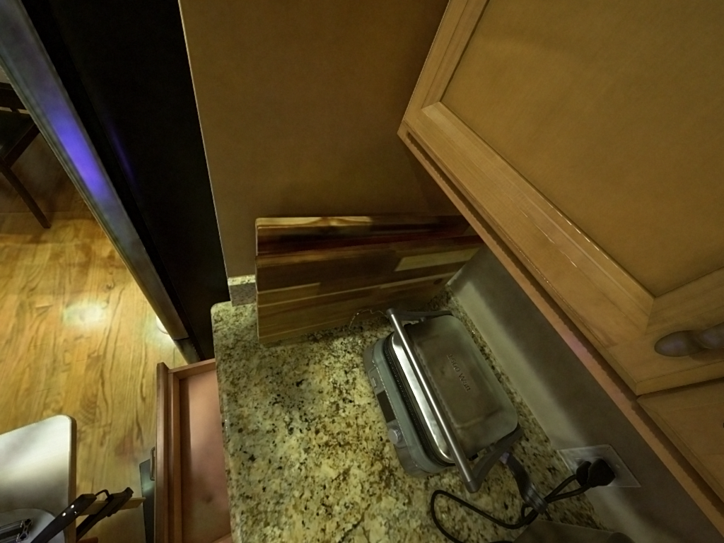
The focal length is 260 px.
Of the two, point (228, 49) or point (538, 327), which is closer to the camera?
point (228, 49)

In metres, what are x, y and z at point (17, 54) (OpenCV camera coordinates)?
(-0.344, -0.217, 0.257)

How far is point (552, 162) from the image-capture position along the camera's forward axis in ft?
0.80

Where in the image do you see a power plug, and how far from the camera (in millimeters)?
(598, 479), 474 millimeters

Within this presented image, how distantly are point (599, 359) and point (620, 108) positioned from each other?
214 mm

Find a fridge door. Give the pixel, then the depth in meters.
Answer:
(49, 92), 0.285 meters

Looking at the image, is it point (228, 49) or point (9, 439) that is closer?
point (228, 49)

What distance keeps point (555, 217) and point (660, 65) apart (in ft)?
0.38

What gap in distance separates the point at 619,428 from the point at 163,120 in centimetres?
89.9

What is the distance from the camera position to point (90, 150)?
339mm

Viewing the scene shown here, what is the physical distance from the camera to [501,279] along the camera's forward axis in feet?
2.13

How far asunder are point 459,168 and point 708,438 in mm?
305

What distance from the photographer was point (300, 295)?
49.4cm

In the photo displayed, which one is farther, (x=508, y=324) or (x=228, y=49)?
(x=508, y=324)

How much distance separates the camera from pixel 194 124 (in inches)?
14.06

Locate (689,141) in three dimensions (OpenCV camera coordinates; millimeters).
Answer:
(218, -86, 172)

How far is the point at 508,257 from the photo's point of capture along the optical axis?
1.009ft

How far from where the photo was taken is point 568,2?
217 millimetres

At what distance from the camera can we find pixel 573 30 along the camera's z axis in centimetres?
21.7
